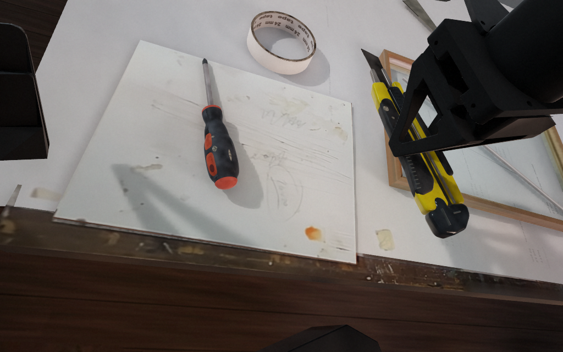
**Tell me if the surface at x=398, y=114 is nearer to the camera than 50 centimeters.
A. No
B. Yes**
B. Yes

**i need the depth for the white masking tape roll at pixel x=293, y=29
A. 21.5 centimeters
B. 41.1 centimeters
C. 78.4 centimeters**
B. 41.1 centimeters

**Camera-to-surface at x=187, y=76 range?
A. 17.9 centimeters
B. 9.8 centimeters
C. 32.6 centimeters**
C. 32.6 centimeters

**What's the z-distance of the surface at x=162, y=217 from the camera?
A. 25.4 centimeters
B. 11.7 centimeters**
A. 25.4 centimeters

**Depth comparison between the surface at x=4, y=63 and the surface at x=152, y=81: which is farther?
A. the surface at x=4, y=63
B. the surface at x=152, y=81**
B. the surface at x=152, y=81

**what is distance between the surface at x=187, y=76 and the white masking tape roll at pixel x=293, y=29
A. 35.3 centimeters
B. 16.8 centimeters**
B. 16.8 centimeters

**Straight-line distance, the surface at x=4, y=63 to the surface at x=147, y=196?
A. 13.0 centimeters
B. 6.3 centimeters
C. 3.0 centimeters
D. 1.4 centimeters**
A. 13.0 centimeters

